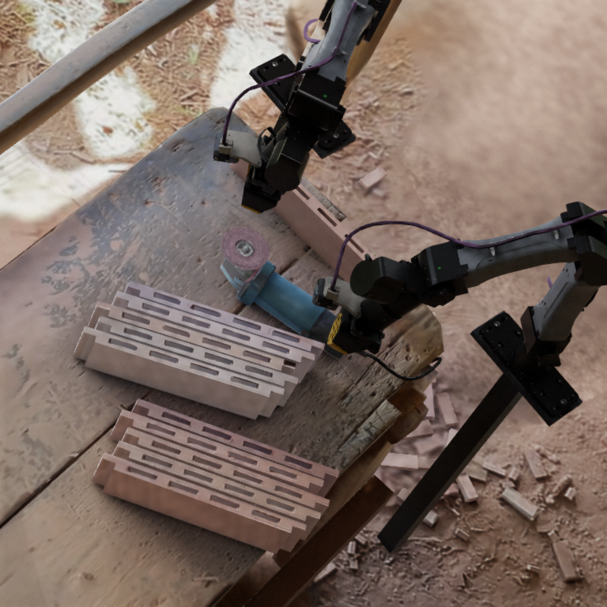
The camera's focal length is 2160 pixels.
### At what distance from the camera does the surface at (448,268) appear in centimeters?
334

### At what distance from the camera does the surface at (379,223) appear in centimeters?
343

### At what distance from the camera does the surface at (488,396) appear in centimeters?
380

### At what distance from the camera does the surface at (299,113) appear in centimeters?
330

